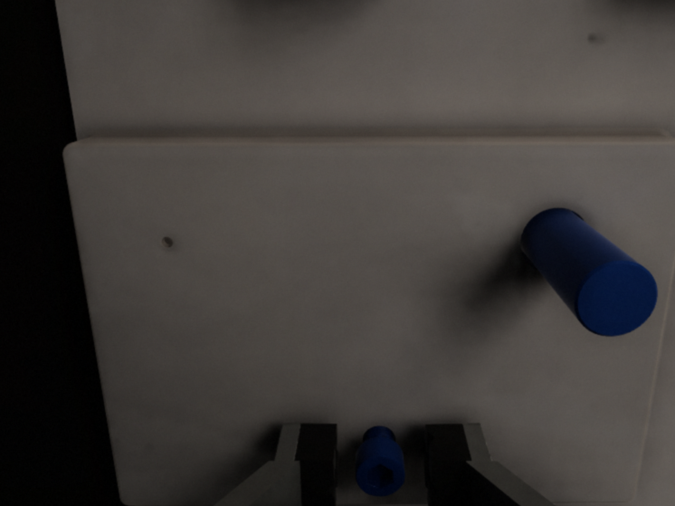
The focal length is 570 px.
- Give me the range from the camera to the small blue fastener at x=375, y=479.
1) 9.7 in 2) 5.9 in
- 2) 5.9 in
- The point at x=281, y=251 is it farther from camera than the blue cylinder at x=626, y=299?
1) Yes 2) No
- 1) Yes
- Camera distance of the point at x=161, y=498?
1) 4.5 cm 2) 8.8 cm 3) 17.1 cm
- 3) 17.1 cm
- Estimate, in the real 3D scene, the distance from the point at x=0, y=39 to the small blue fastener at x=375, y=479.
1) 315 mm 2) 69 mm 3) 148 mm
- 3) 148 mm
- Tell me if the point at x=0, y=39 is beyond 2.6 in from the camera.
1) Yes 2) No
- 1) Yes
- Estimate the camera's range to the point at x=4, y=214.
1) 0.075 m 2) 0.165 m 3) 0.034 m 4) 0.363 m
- 2) 0.165 m
